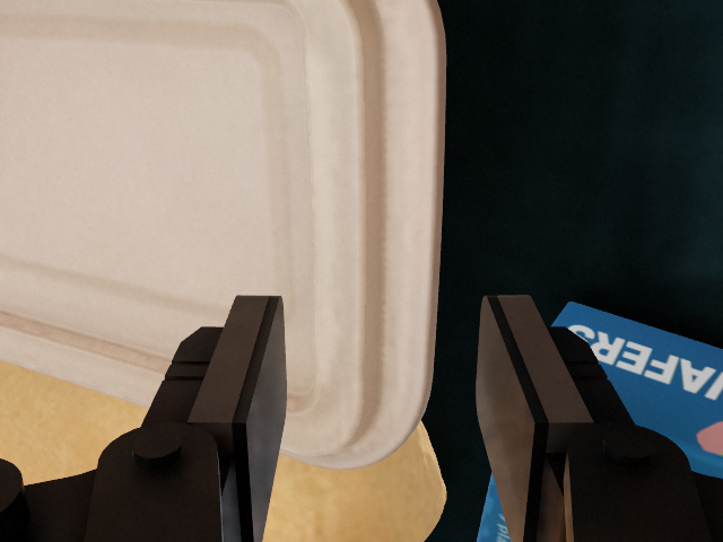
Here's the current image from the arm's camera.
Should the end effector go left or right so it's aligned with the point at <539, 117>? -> right
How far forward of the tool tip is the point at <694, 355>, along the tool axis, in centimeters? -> 6.0 cm
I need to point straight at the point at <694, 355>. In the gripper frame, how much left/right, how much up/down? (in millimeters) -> 75 mm to the right / 31 mm down
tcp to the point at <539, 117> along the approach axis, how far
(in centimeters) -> 8.9 cm
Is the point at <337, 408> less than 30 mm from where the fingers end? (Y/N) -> N
